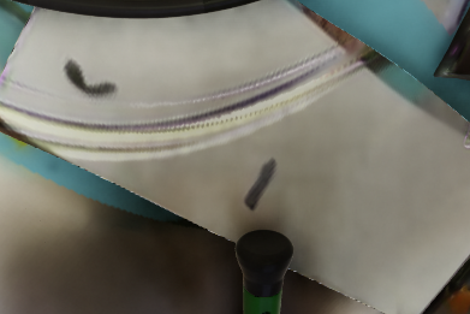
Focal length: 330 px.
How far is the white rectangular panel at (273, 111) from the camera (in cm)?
9.5
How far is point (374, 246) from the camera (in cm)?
11.5
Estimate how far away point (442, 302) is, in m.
0.133
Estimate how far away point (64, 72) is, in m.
0.085
